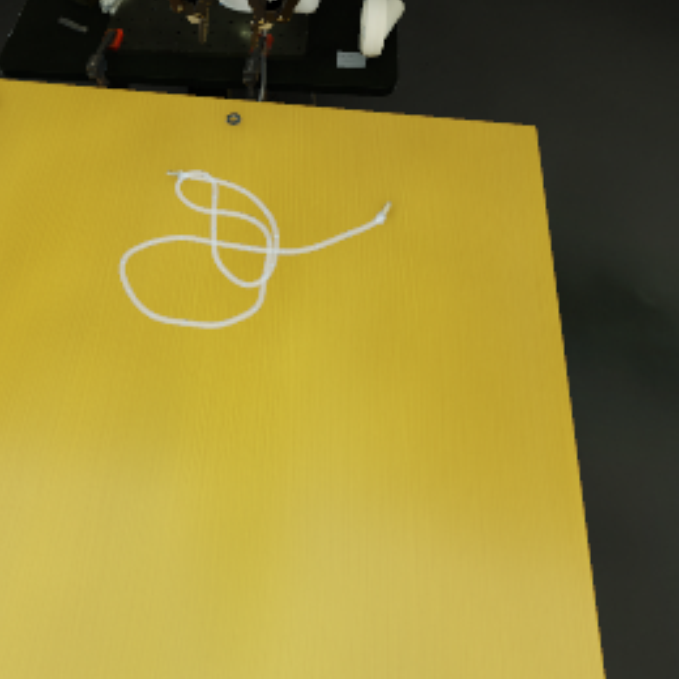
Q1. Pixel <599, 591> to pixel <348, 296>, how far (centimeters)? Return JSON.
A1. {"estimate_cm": 119.0}

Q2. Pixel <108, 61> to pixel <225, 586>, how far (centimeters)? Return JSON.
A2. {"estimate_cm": 65.6}

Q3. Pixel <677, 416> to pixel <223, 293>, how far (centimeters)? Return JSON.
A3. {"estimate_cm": 142.6}

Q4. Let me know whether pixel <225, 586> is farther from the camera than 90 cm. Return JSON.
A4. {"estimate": false}

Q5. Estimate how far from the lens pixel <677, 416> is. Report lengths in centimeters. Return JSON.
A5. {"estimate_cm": 171.0}

